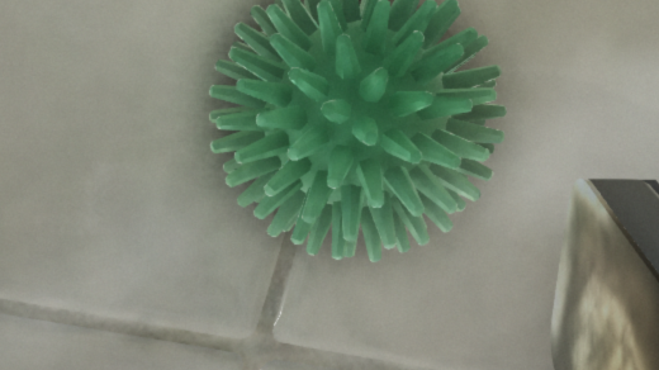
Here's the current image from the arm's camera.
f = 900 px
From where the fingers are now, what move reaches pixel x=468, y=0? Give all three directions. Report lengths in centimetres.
right by 3.0 centimetres, up by 1.0 centimetres, forward by 6.2 centimetres
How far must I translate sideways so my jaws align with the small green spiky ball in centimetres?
right by 0.8 centimetres
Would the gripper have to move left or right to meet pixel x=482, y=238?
right
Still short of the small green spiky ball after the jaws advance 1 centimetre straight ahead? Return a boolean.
true
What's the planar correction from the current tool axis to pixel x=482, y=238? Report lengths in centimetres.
right by 3.5 centimetres, down by 3.0 centimetres
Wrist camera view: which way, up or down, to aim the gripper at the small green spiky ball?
up
